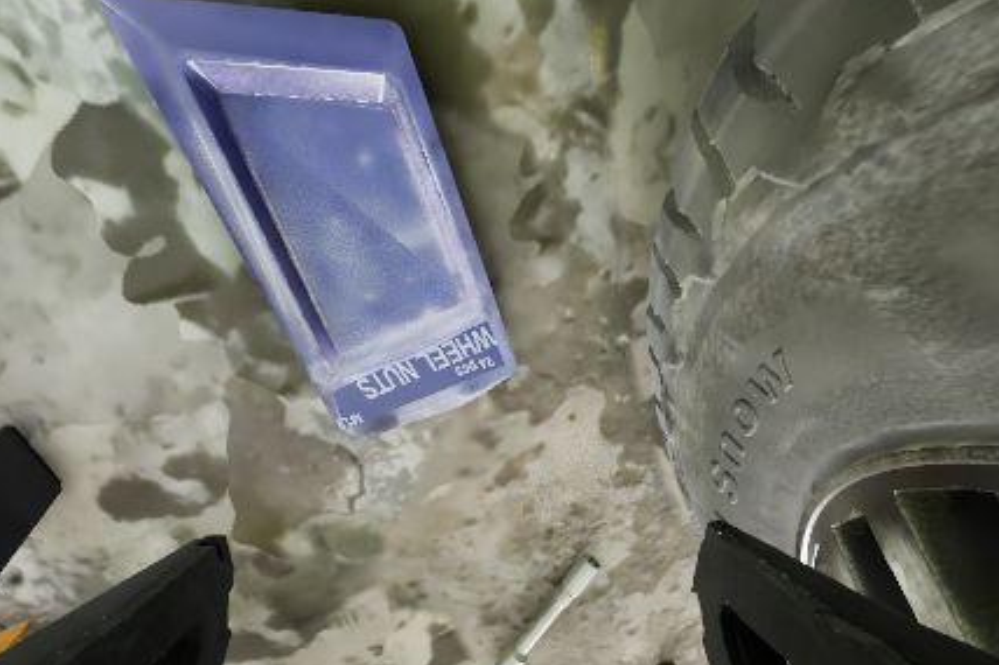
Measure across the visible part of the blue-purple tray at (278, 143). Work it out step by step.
Real span ~ 13.6 cm
Opposite edges: (226, 230), (431, 115)
Apparent span = sqrt((431 - 226)**2 + (230 - 115)**2) = 235 px
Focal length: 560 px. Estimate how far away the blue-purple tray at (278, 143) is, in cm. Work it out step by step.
Depth = focal length * real span / apparent span = 560 * 13.6 / 235 = 32.4 cm
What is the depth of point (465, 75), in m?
0.341
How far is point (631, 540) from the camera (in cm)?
53.9
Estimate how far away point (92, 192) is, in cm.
32.6
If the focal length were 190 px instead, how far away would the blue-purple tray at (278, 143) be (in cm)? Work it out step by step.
Depth = focal length * real span / apparent span = 190 * 13.6 / 235 = 11.0 cm
